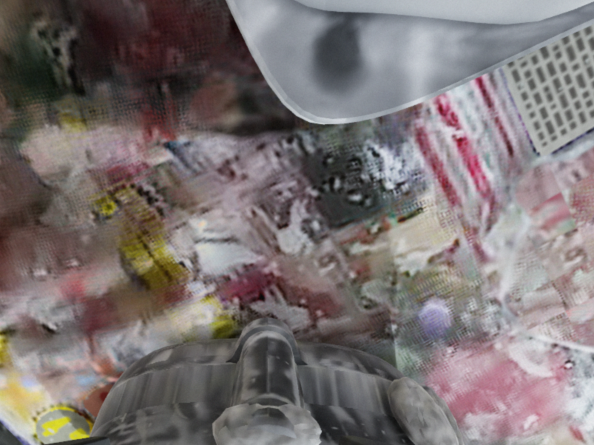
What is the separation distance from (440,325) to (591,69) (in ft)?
0.30

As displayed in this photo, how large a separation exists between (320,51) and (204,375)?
9.3 centimetres

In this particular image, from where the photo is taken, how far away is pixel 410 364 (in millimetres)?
149

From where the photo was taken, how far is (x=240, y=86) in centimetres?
11.9

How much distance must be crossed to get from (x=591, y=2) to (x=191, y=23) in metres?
0.09

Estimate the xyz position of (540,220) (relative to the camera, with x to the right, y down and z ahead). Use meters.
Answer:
(0.081, 0.000, 0.138)

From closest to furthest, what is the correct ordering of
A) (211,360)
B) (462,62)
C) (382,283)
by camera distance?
(462,62) → (211,360) → (382,283)

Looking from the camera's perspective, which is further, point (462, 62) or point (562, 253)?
point (562, 253)

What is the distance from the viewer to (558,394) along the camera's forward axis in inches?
6.18

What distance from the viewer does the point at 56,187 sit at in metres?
0.12

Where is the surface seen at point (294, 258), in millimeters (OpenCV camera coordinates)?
(-2, 13, 135)

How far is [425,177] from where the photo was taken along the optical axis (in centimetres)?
13.1

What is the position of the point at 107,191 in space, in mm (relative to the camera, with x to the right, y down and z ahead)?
(-64, -10, 123)

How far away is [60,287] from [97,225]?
0.086 ft

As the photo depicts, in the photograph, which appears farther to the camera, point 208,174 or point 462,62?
point 208,174

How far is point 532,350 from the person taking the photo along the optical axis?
15.1cm

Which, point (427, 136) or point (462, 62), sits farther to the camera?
point (427, 136)

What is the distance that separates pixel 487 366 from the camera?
151 millimetres

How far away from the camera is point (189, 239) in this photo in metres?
0.13

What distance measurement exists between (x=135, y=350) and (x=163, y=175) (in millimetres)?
66

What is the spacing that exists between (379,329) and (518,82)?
0.299 feet

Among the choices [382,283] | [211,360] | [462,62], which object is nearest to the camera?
[462,62]

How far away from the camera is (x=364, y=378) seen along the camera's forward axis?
4.68 inches
